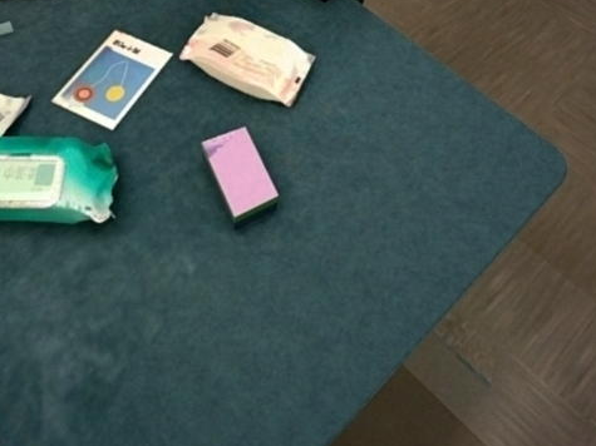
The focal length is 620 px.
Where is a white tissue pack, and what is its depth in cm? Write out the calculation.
Pixel: (279, 62)
Edges: (194, 33), (302, 82)
Apparent span = √((302 - 194)² + (82 - 33)²) = 119 px
Real span ≈ 16.6 cm
Distance = focal length × real span / apparent span = 620 × 16.6 / 119 = 86.5 cm
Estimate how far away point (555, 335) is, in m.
1.428
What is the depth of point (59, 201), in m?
0.674
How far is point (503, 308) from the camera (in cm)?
145.7
